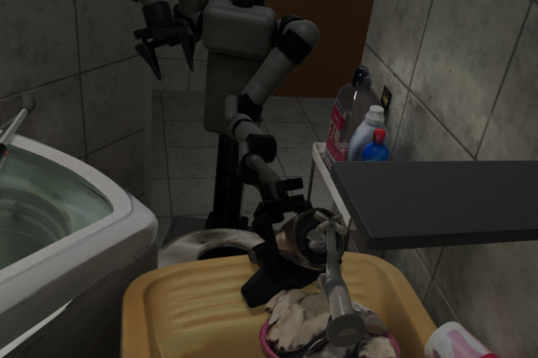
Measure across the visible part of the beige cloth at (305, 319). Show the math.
Real span ~ 12.2 cm
Endpoints: (269, 321), (330, 318)
Span in the image = sqrt((330 - 269)**2 + (321 - 318)**2) = 61 px
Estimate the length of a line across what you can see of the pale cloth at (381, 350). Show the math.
Real span ~ 7.0 cm
Endpoints: (358, 350), (397, 350)
Span in the image = 397 - 358 = 39 px
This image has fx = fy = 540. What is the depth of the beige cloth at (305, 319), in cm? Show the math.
Distance = focal length * real span / span in the image = 540 * 12.2 / 61 = 108.0 cm
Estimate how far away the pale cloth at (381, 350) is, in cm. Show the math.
Distance = focal length * real span / span in the image = 540 * 7.0 / 39 = 96.9 cm
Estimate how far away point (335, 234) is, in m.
1.04
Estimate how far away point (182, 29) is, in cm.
107.7
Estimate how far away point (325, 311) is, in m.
1.03
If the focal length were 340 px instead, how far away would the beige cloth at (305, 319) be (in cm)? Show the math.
Distance = focal length * real span / span in the image = 340 * 12.2 / 61 = 68.0 cm
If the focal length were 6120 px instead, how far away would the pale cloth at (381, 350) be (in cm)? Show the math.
Distance = focal length * real span / span in the image = 6120 * 7.0 / 39 = 1098.5 cm
